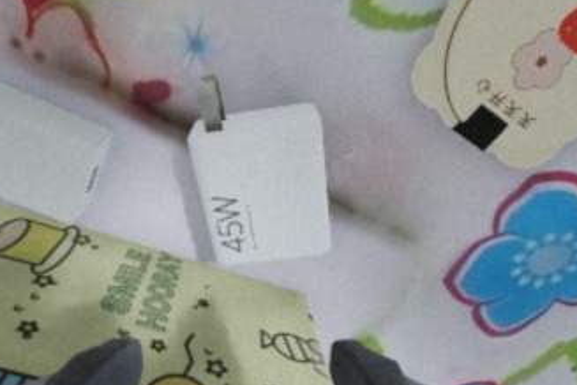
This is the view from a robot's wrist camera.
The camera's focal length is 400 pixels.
What would it take, sideways and vertically, for the arm to point at the white charger at (258,212)? [centimeters]

Right: 0.8cm, then up: 1.4cm.

Specify the displacement of the fingertips to the cream cartoon compact at (523,46), resolved along the gripper's left-right, up-down and forward-back axes. [centimeters]

Right: 9.9cm, then up: 7.2cm, then forward: 7.7cm.

Report the small white charger at (46,156)'s offset above or below the gripper's aim line in the gripper's frame. [centimeters]

Up: 3.4cm.

How much distance separates the camera from the small white charger at (46,156)? [centimeters]

14.8cm.

Report the depth value at the white charger at (258,212). [centimeters]

15.1cm.

Would you need to slide right to line up with the small white charger at (46,156)? True or false?

False.

